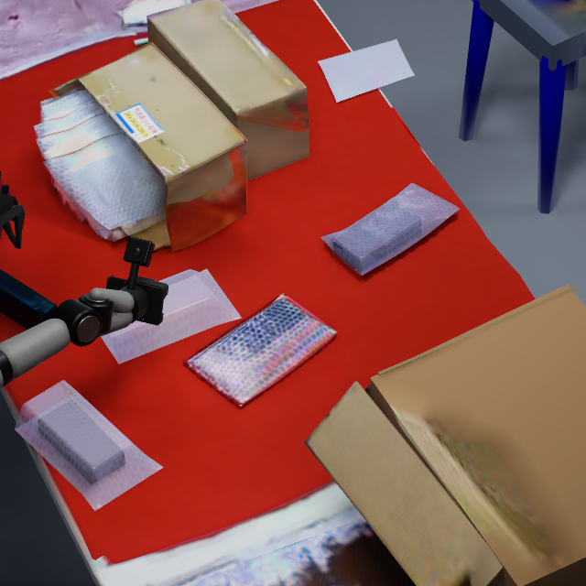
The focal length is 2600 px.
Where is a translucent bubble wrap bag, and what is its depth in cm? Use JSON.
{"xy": [101, 471], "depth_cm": 426.7}
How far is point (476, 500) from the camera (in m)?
3.898
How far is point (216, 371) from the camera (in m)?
4.451
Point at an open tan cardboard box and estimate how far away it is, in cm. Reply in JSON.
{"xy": [135, 92], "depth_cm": 473.7}
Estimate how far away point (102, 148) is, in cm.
471.7
